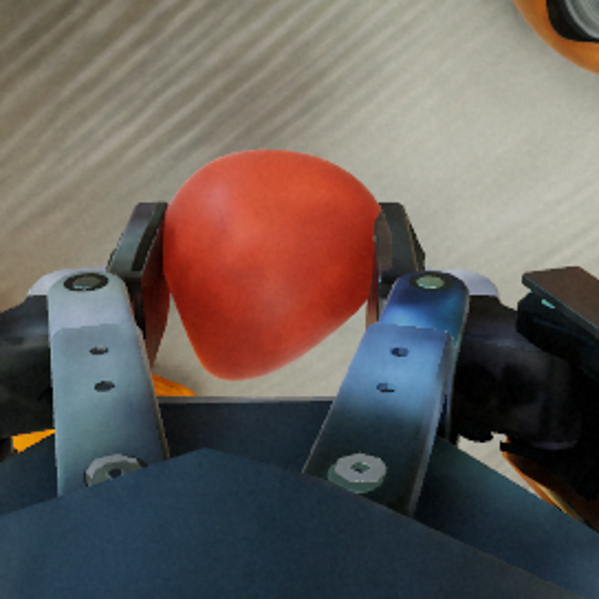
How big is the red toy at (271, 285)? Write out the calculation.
True size ≈ 4.0 cm
Endpoints: (271, 149), (271, 372)
Size in the image = 372 - 149 = 223 px
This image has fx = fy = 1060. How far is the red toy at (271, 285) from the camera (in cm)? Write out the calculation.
Depth = focal length * true size / size in the image = 1060 * 4.0 / 223 = 19.0 cm
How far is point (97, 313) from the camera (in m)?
0.152
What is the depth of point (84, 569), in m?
0.067
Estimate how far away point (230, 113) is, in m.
0.243
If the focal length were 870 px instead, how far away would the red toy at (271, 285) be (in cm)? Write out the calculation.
Depth = focal length * true size / size in the image = 870 * 4.0 / 223 = 15.6 cm
